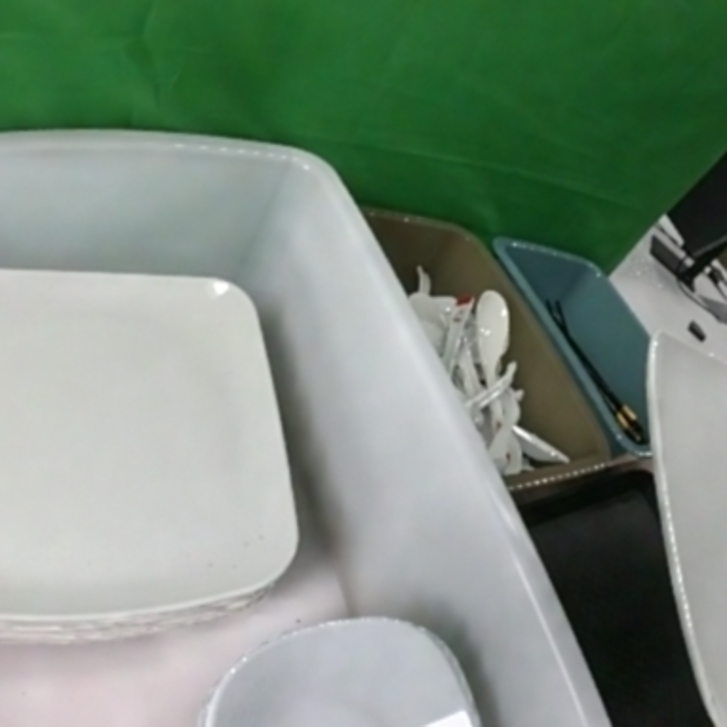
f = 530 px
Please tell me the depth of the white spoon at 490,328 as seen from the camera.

Approximately 19.3 in.

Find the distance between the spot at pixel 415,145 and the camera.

Estimated at 18.3 in.

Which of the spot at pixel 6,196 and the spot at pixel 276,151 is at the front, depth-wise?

The nearer one is the spot at pixel 6,196.

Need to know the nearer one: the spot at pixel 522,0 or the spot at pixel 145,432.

The spot at pixel 145,432 is closest.

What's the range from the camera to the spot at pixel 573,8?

Looks like 14.4 in.

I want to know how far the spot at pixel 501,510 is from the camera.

Close to 9.7 in.

